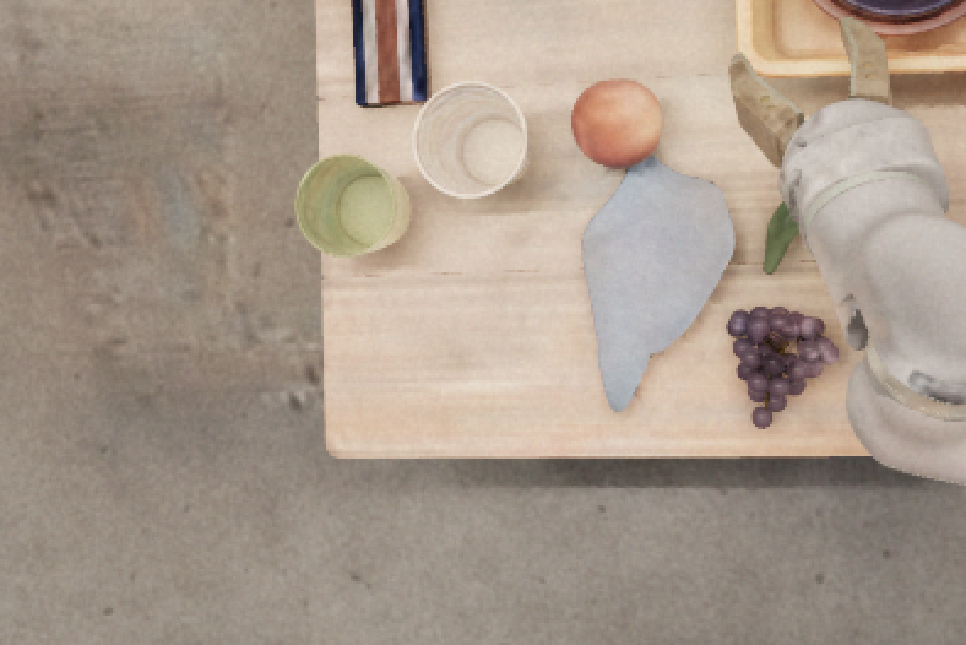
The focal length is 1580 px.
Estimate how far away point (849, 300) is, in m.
0.90
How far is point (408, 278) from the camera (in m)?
1.30
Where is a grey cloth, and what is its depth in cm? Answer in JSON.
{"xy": [636, 275], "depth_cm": 124.9}
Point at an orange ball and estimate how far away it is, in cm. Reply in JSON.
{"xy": [631, 133], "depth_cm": 119.6}
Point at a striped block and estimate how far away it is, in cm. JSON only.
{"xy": [400, 28], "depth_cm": 128.1}
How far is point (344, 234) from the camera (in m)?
1.30
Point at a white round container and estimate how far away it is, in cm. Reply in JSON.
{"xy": [457, 148], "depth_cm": 127.7}
